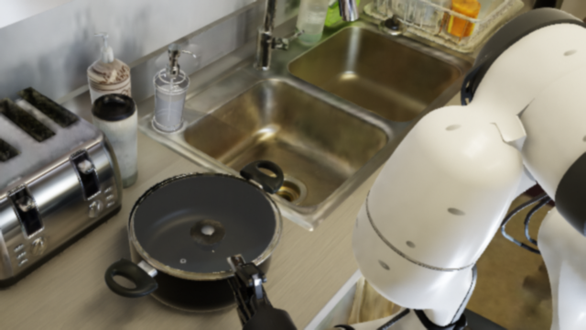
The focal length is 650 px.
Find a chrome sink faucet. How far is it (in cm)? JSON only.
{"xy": [270, 42], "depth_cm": 162.1}
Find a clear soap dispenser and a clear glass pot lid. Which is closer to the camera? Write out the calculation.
Clear soap dispenser: at (172, 100), depth ~ 137.4 cm
Clear glass pot lid: at (223, 207), depth ~ 113.2 cm
Comparison: 113.2 < 137.4
Closer to the camera: clear glass pot lid
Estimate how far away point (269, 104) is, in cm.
167.7
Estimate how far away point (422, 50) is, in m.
1.822
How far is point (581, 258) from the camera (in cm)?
74.4
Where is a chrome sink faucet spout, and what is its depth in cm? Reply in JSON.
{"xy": [350, 10], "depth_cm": 147.6}
